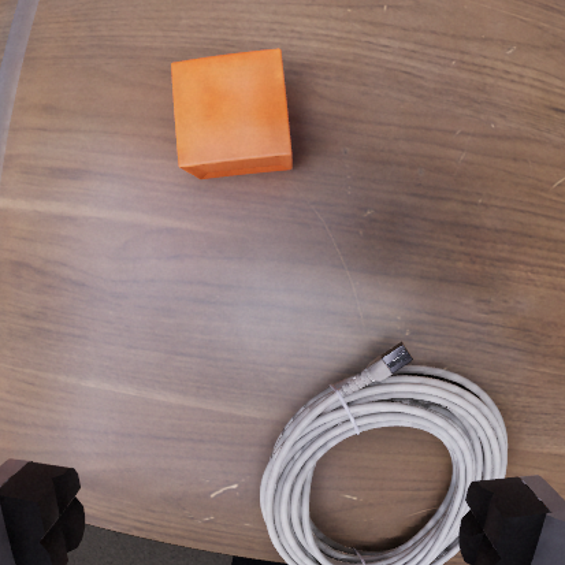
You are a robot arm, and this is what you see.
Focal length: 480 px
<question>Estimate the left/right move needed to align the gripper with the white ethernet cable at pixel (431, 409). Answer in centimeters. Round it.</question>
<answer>My estimate is 9 cm right.</answer>
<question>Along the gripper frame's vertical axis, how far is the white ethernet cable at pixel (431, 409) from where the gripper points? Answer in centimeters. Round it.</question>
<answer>Move the gripper 4 cm down.</answer>
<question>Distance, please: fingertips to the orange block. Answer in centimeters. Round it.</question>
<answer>Around 18 cm, I'd say.</answer>
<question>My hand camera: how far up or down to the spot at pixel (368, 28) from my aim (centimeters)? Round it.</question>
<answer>18 cm up.</answer>
